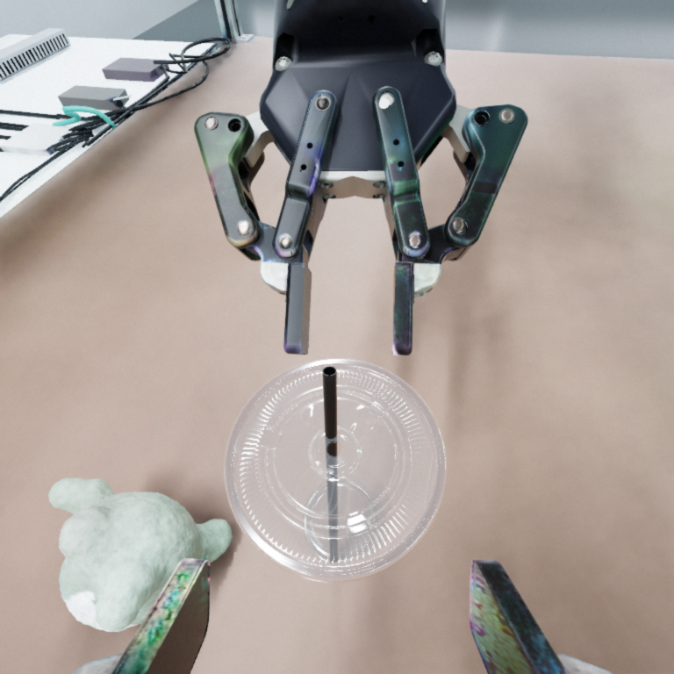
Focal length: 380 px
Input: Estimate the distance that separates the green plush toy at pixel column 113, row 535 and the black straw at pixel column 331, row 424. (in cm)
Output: 14.7 centimeters.
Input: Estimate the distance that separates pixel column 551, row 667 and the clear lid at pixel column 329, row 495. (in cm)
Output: 9.9 centimeters.
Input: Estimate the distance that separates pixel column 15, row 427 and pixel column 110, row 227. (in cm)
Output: 29.0 centimeters.
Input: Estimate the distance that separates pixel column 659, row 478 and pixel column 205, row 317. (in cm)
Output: 43.5 centimeters.
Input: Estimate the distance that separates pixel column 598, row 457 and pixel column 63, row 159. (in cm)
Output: 87.7 centimeters.
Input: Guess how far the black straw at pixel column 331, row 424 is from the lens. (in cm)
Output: 17.0 centimeters.
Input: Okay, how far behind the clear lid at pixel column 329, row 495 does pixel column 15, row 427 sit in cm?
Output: 18.3 centimeters.
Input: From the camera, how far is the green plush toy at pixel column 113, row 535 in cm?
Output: 21.1 centimeters.
